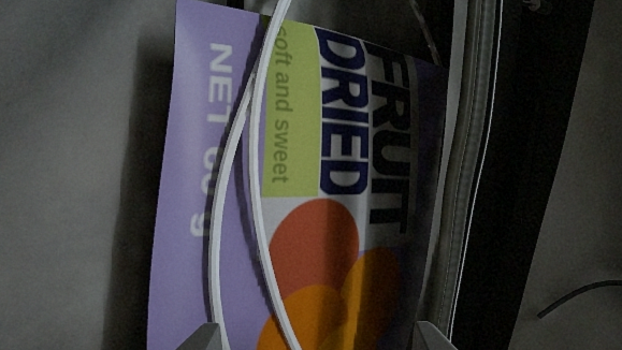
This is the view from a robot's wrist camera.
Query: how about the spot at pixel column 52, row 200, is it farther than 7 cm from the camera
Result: Yep.
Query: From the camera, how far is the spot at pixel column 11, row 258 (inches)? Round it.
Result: About 6 in.
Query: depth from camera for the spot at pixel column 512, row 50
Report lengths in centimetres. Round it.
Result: About 19 cm.
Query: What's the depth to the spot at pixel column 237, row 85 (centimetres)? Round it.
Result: About 15 cm.
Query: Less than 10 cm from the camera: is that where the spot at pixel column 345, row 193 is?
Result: Nope.
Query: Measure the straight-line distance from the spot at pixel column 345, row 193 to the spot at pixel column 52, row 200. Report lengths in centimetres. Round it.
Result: About 8 cm.
